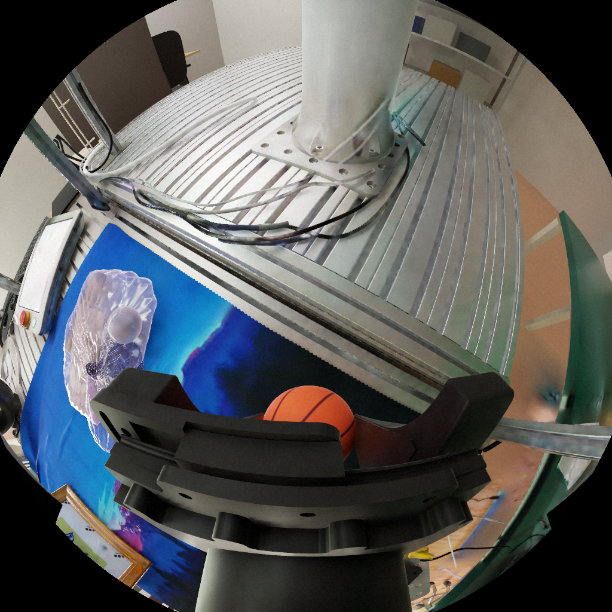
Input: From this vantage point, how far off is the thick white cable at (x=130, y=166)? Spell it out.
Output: Three hundred two millimetres.
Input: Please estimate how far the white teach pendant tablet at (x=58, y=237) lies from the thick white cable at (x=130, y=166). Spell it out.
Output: Two hundred ninety-six millimetres.
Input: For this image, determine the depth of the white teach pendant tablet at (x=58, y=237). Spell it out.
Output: Three hundred thirteen millimetres.
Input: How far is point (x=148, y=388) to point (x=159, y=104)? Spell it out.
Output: Eight hundred ninety-seven millimetres.
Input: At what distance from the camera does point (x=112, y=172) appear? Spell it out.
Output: Two hundred ninety-eight millimetres.
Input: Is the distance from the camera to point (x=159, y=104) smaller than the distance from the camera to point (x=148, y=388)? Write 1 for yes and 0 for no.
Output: 0
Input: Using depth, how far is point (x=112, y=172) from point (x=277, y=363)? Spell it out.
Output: Five hundred fourteen millimetres.
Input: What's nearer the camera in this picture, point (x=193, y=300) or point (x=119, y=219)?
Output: Point (x=193, y=300).
